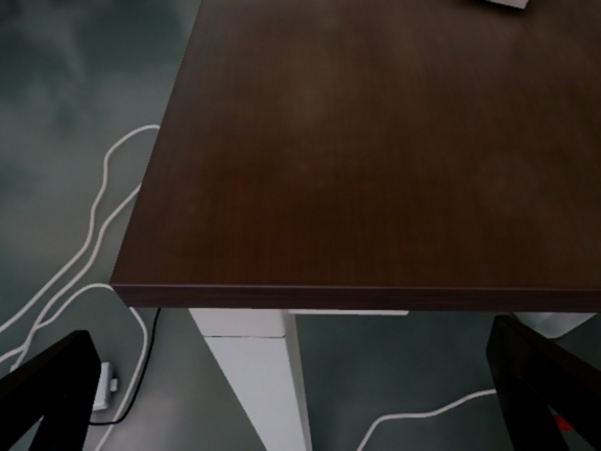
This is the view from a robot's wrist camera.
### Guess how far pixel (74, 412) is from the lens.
100 millimeters.

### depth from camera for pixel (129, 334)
974 millimeters.

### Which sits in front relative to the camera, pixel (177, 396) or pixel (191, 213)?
Pixel (191, 213).

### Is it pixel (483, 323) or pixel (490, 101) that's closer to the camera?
Pixel (490, 101).

